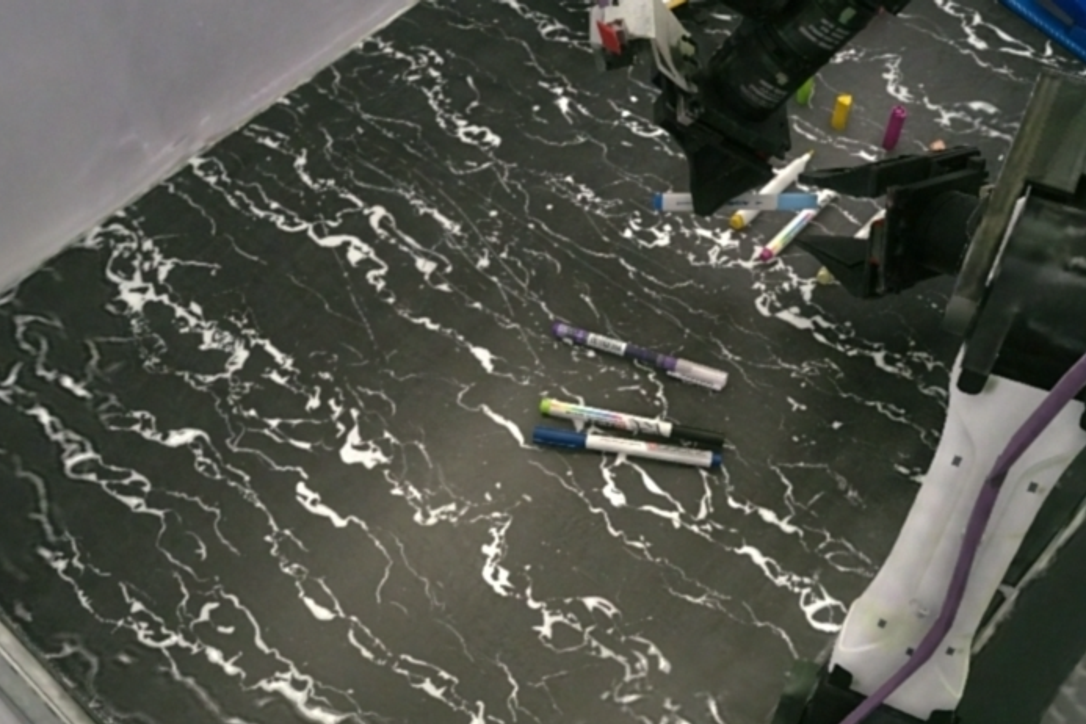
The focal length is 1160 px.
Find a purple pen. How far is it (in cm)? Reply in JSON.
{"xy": [599, 340], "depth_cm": 91.9}
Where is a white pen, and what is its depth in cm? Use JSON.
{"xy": [629, 422], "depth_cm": 87.6}
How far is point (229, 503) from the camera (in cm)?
86.3
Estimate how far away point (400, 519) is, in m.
0.850
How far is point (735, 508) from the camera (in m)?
0.844
